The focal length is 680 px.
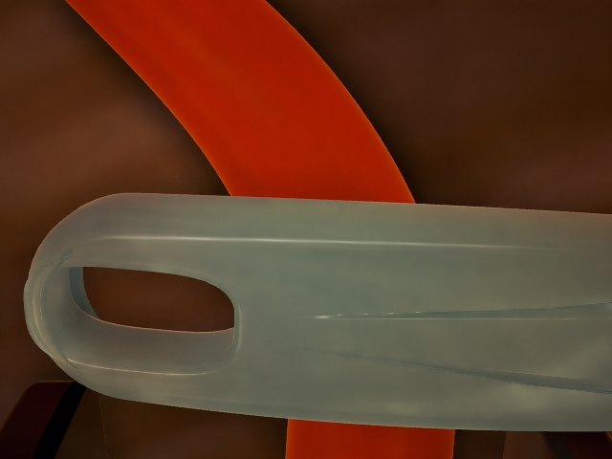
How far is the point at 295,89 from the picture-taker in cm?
6.0

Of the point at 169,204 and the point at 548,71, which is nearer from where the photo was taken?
the point at 169,204

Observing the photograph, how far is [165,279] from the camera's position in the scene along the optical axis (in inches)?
3.31

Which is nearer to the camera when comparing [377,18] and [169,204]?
[169,204]

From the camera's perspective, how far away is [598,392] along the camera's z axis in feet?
0.173

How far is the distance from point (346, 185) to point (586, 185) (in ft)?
0.109

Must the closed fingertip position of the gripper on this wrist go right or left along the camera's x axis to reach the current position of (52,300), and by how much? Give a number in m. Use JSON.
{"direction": "left", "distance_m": 0.020}

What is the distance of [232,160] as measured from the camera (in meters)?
0.062

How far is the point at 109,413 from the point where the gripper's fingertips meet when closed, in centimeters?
2.8

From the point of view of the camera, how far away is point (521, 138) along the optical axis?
0.251 feet

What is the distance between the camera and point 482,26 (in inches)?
2.84

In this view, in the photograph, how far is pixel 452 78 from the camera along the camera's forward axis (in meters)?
0.074

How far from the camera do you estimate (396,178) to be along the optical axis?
6.6cm

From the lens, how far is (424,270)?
0.048 meters

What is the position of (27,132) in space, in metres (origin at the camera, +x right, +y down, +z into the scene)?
(-0.032, -0.011, 0.077)

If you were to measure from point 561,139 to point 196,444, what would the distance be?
6.1 centimetres

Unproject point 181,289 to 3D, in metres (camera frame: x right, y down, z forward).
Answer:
(-0.015, 0.007, 0.084)

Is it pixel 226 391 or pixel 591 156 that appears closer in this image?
pixel 226 391

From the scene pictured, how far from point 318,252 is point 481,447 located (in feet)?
0.187

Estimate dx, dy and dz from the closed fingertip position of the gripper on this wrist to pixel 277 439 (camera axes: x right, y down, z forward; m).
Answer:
(-0.004, 0.004, 0.011)

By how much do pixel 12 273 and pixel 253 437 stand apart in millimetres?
38

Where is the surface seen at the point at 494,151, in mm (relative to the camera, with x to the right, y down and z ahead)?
(21, -9, 77)

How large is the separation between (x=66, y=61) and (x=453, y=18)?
0.042 m

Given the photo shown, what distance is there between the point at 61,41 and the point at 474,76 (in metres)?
0.045
